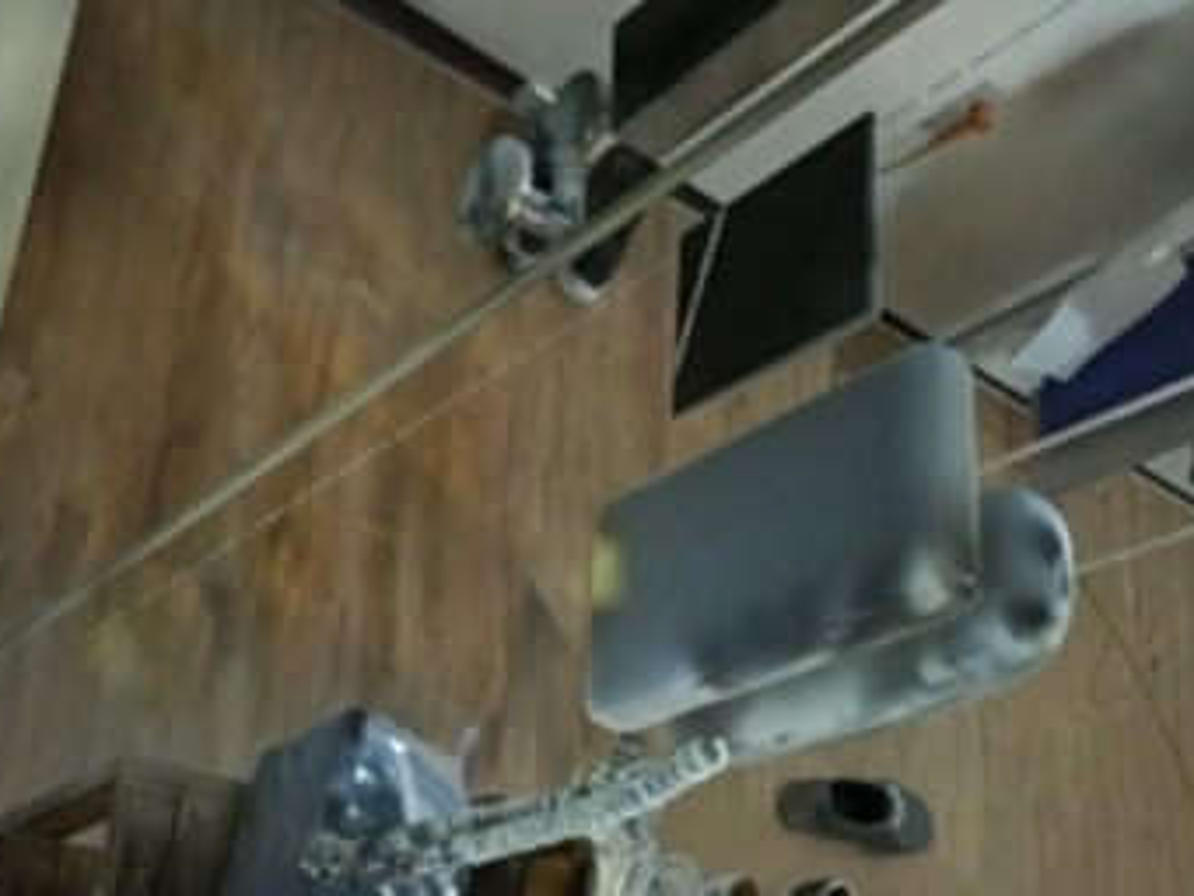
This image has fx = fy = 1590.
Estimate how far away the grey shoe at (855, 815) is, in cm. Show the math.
Physical size: about 11.0 cm
Edges: (852, 853), (860, 777)
Size in the image = sqrt((860 - 852)^2 + (853 - 777)^2) = 76 px
Depth = focal length * physical size / size in the image = 1590 * 11.0 / 76 = 230.1 cm
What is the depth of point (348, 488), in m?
1.903
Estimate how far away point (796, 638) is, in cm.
56.9
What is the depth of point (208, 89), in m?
1.928
